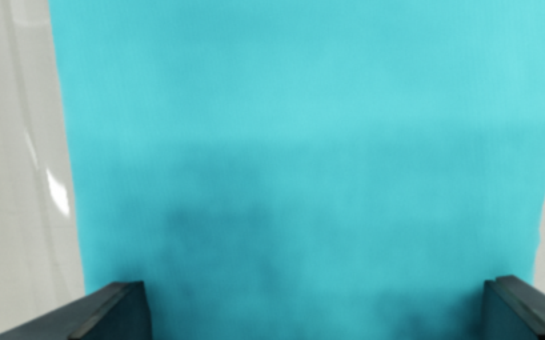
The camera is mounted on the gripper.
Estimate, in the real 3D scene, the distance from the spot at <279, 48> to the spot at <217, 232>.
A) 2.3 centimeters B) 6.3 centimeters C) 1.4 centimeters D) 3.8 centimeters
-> D
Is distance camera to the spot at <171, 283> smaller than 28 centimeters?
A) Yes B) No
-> A
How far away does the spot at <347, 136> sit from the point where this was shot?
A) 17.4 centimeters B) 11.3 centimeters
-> B
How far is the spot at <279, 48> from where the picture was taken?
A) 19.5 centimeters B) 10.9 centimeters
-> B
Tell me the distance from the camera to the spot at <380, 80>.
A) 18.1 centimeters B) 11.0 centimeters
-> B
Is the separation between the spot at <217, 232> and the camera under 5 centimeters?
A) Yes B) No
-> B
